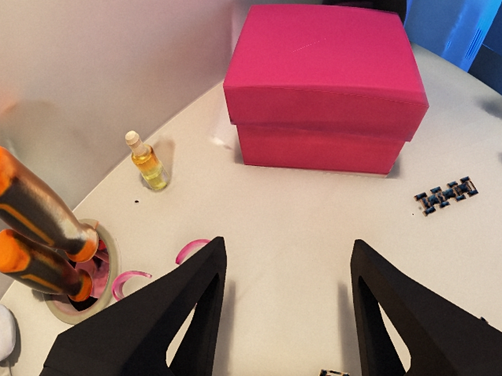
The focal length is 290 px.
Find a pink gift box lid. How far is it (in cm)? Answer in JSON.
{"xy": [317, 82], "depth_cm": 13.2}
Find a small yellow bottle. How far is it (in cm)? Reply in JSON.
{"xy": [151, 168], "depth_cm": 16.5}
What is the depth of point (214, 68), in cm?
22.1
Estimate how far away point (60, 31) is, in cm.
10.0
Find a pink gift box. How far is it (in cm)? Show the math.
Pixel: (297, 156)
Edges: (239, 143), (396, 159)
Size in the image = √((396 − 239)² + (159 − 143)²) = 158 px
Actual size ≈ 9.9 cm
Depth = focal length × actual size ÷ size in the image = 290 × 9.9 ÷ 158 = 18.2 cm
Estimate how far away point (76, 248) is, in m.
0.139
